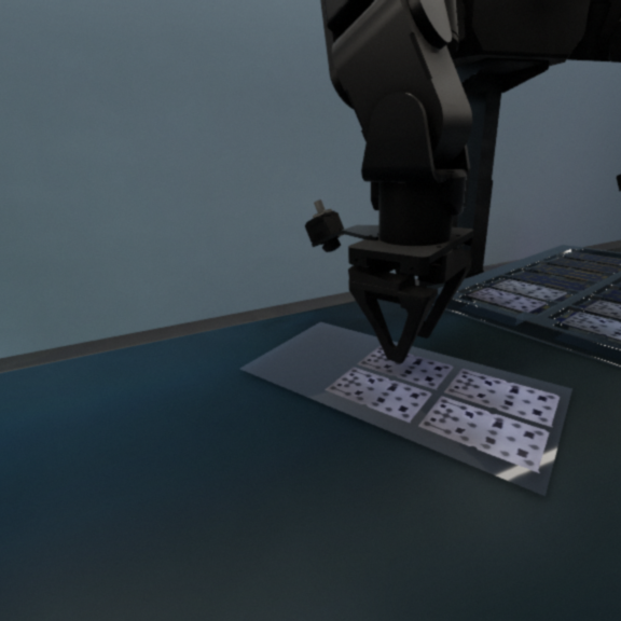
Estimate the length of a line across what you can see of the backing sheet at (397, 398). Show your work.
Physical size ≈ 25.5 cm
Edges: (253, 360), (558, 442)
Size in the image = √((558 − 253)² + (442 − 360)²) = 316 px
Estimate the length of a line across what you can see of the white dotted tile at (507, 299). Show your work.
Physical size ≈ 7.4 cm
Edges: (476, 292), (537, 307)
Size in the image = √((537 − 476)² + (307 − 292)²) = 63 px
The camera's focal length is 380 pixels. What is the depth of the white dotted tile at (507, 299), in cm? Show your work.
Depth = focal length × physical size / size in the image = 380 × 7.4 / 63 = 44.6 cm
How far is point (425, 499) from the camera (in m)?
0.219
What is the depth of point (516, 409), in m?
0.285
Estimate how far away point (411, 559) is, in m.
0.188
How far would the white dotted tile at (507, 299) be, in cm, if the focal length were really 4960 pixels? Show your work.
Depth = focal length × physical size / size in the image = 4960 × 7.4 / 63 = 582.6 cm
